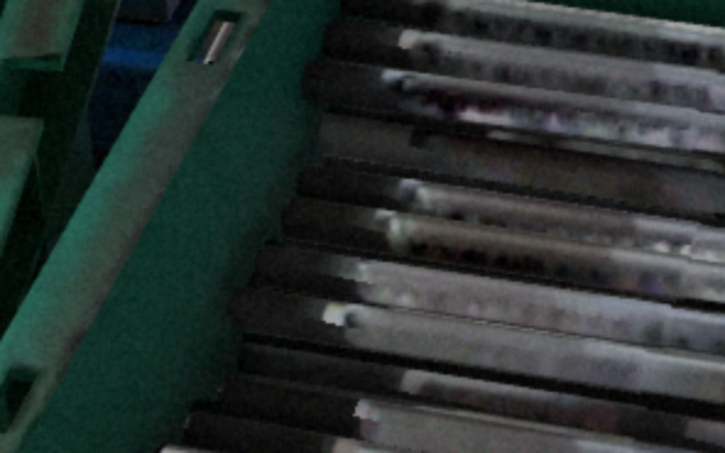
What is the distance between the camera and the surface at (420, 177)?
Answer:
1.123 m
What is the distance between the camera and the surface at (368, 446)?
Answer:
1.051 m
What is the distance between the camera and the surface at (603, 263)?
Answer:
1.078 m
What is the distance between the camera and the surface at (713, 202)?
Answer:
1.096 m
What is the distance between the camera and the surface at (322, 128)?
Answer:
1.124 m
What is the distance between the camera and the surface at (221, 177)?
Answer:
1.080 m
